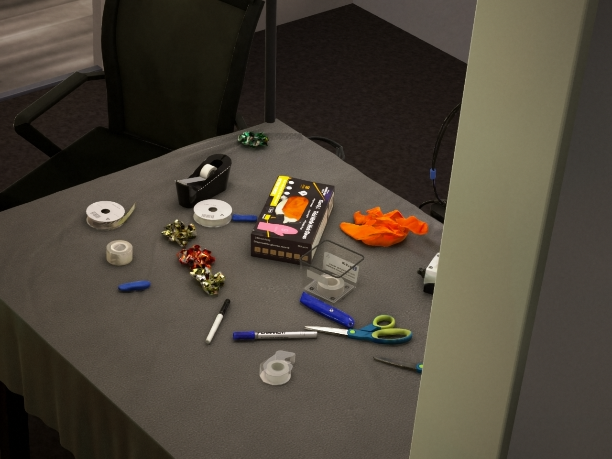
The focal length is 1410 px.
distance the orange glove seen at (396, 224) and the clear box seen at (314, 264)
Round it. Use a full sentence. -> Measured in 3D, the distance from the orange glove seen at (396, 224) to the clear box seen at (314, 264) is 0.2 m.
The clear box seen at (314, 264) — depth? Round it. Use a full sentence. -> The estimated depth of the clear box seen at (314, 264) from the camera is 2.9 m.
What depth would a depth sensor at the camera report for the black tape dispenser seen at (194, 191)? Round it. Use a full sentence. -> Relative to the camera, the black tape dispenser seen at (194, 191) sits at a depth of 3.1 m.
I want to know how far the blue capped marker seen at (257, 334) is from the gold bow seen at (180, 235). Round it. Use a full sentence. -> Between the blue capped marker seen at (257, 334) and the gold bow seen at (180, 235), the distance is 0.4 m.
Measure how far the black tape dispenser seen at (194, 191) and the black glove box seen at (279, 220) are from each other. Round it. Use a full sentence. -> The Euclidean distance from the black tape dispenser seen at (194, 191) to the black glove box seen at (279, 220) measures 0.2 m.
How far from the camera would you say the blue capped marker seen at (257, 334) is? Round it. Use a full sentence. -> The camera sees the blue capped marker seen at (257, 334) at a depth of 2.7 m.
